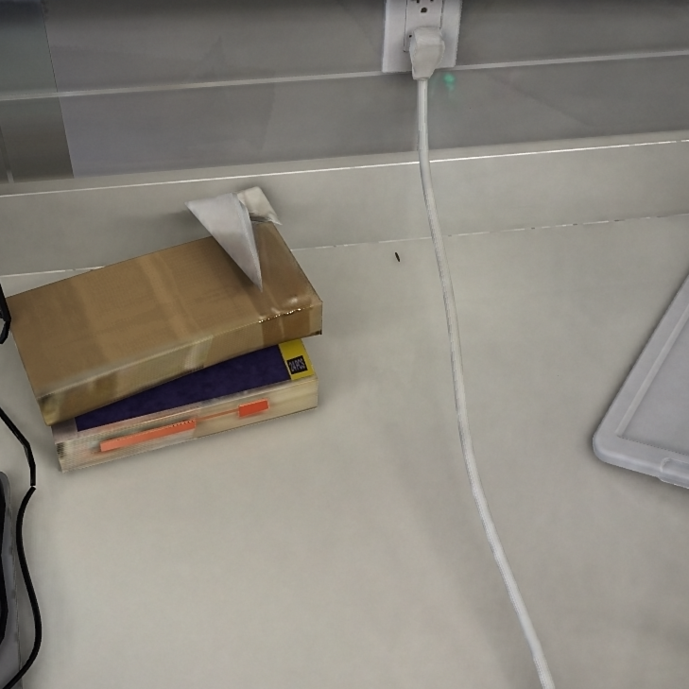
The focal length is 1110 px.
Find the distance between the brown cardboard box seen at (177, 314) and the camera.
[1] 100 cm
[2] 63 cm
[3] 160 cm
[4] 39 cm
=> [1] 100 cm
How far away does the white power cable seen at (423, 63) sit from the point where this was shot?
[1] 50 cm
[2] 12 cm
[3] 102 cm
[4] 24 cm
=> [3] 102 cm
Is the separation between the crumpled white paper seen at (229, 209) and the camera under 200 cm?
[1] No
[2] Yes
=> [2] Yes
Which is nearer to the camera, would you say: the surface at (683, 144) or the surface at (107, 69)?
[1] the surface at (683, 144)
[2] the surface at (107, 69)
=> [2] the surface at (107, 69)
